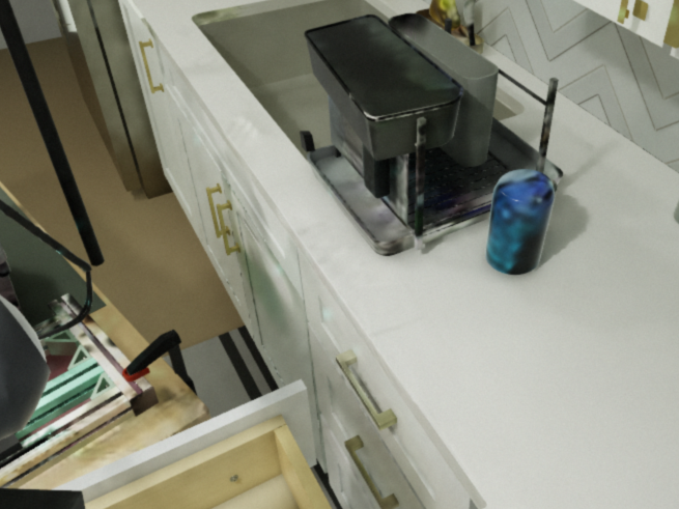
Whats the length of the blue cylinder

About 0.15 meters

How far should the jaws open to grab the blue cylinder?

About 0.08 meters

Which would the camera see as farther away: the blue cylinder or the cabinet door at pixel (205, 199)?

The cabinet door

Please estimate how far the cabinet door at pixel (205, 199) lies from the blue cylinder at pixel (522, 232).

About 1.18 meters

